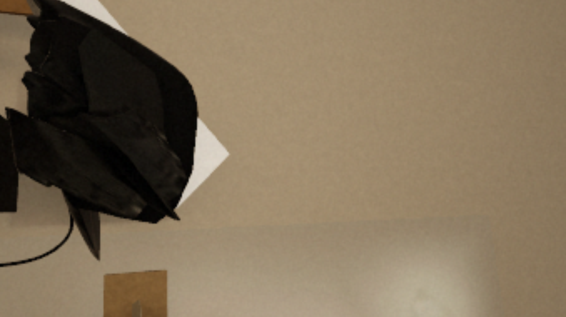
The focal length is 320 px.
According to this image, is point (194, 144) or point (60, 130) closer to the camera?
point (60, 130)

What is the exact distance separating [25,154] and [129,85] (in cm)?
16.8

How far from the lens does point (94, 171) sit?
379 mm

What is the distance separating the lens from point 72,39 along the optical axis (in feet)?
1.300

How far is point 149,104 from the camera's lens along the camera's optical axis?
0.440m

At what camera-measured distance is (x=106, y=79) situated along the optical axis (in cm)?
40.4

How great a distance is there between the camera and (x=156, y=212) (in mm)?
457

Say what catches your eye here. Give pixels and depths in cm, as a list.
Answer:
- black jacket (131,112): 42.3 cm

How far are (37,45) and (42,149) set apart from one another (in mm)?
162

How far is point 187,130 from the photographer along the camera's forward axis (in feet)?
1.647

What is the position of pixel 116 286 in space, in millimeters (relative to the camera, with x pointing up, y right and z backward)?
(-368, -542, -804)

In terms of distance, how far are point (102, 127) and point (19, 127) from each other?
0.103 metres

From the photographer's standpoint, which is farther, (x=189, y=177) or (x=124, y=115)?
(x=189, y=177)

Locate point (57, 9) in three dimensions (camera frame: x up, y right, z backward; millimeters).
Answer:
(223, -366, -398)

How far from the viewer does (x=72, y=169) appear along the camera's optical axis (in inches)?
14.23

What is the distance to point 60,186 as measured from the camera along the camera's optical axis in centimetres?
35.5

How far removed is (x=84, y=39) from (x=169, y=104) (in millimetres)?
153

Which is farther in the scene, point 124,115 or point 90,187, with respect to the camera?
point 124,115
